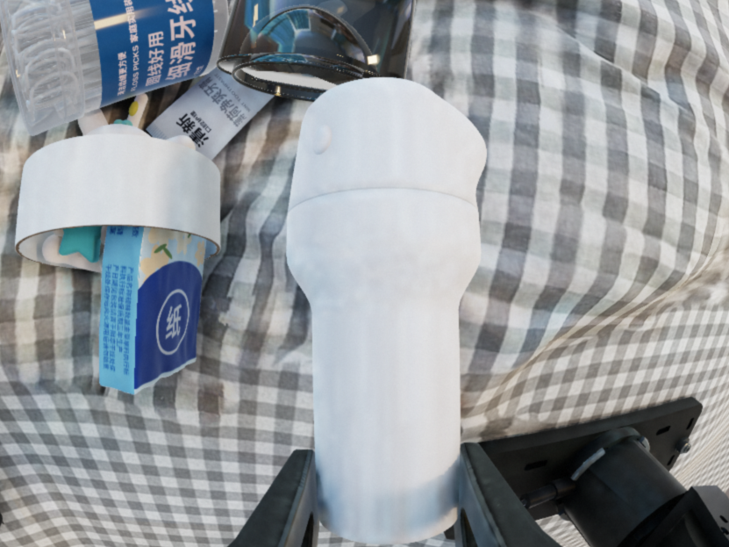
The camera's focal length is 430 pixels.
Test item: indicate whether the blue tissue packet seen at (164, 269) is located left or right of the gripper.
Answer:
Left.
Which way is the clear plastic container seen at (151, 12), left or right of the gripper jaws?
Answer:
Left.
Say the depth of the clear plastic container seen at (151, 12). In meters, please. No need to be exact.
Answer:
0.12 m.
From the camera's perspective on the wrist, up or down to point at the blue tissue packet seen at (164, 269)?
Answer:
Up.
